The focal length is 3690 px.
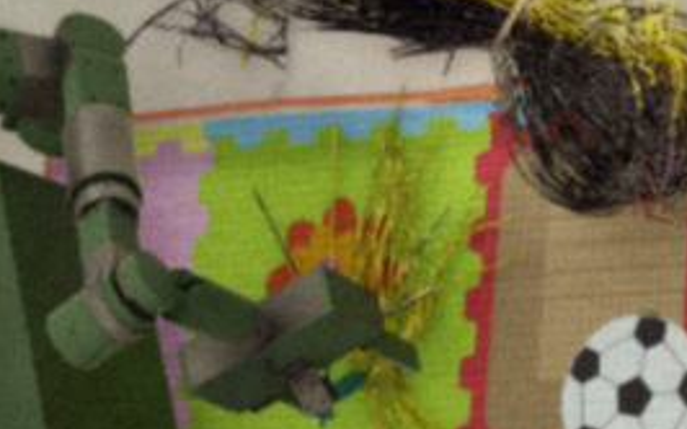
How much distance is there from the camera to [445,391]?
122.31 inches

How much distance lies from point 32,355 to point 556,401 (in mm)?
434

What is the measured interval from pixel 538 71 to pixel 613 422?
11.73 inches

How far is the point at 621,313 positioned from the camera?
3.024m

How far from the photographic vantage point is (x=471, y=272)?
311.9 centimetres

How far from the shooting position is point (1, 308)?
10.124 feet

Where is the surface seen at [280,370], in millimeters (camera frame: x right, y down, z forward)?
(-51, 127, 3007)

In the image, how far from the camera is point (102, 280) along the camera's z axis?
9.456 feet

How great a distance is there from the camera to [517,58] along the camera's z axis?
309.5cm

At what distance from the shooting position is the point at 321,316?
294.6 cm

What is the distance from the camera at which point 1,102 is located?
3.128 meters

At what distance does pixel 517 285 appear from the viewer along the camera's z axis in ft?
10.134

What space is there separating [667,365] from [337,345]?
26.8 centimetres

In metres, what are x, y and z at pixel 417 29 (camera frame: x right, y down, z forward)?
(0.064, -0.160, 3.192)

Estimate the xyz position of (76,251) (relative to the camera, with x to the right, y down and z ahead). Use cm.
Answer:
(-22.9, 3.2, 317.3)
